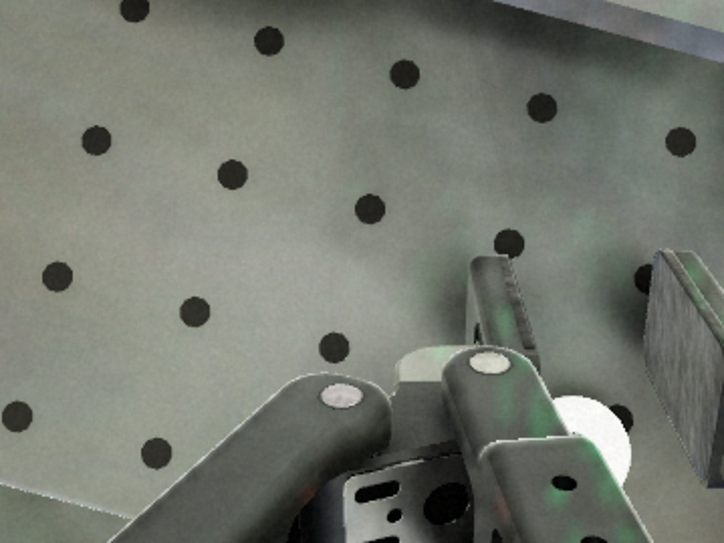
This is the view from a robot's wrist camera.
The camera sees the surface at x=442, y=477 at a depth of 12 cm.
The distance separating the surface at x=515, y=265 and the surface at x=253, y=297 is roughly 5 cm.
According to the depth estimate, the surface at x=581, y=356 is 18 cm from the camera.
